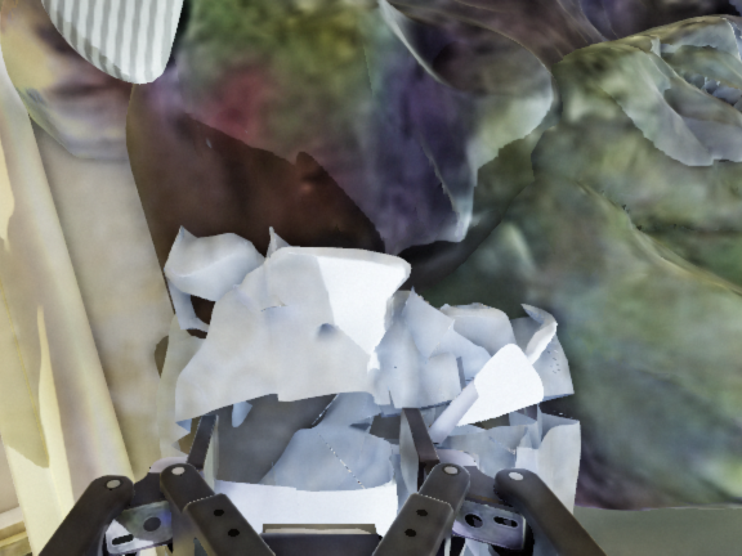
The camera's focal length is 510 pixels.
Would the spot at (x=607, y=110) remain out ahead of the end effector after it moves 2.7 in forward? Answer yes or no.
no
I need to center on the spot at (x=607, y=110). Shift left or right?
right
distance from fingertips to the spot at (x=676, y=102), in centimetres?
around 24.7 cm
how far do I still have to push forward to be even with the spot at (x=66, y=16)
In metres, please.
around 0.019 m
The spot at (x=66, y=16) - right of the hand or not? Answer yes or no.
no
